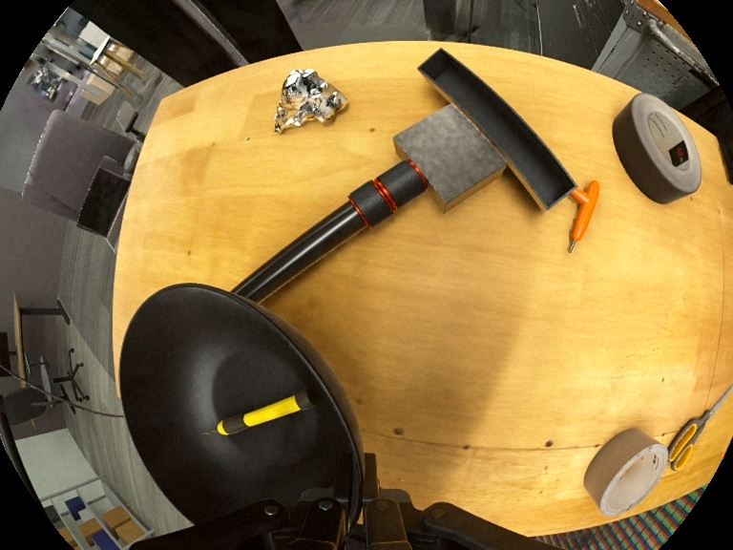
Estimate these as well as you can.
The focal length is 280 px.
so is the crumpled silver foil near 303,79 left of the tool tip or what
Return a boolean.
true

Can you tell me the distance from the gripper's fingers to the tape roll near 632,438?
0.296 meters

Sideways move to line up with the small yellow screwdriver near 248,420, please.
0.072 meters left

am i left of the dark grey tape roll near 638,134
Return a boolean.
true

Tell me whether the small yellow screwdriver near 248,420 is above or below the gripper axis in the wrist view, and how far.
0.005 meters up

